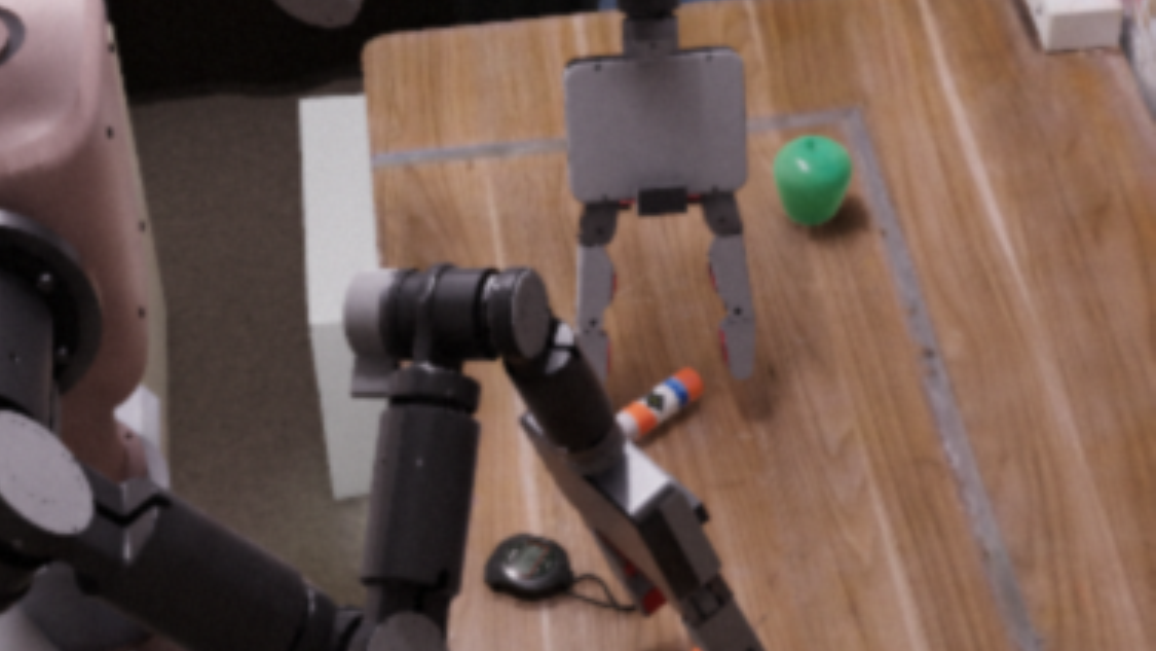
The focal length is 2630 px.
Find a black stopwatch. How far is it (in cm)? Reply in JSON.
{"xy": [528, 581], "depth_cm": 210.3}
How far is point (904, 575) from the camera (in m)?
2.093
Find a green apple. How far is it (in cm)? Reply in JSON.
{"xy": [809, 195], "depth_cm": 236.0}
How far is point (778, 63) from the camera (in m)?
2.586
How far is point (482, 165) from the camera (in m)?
2.518
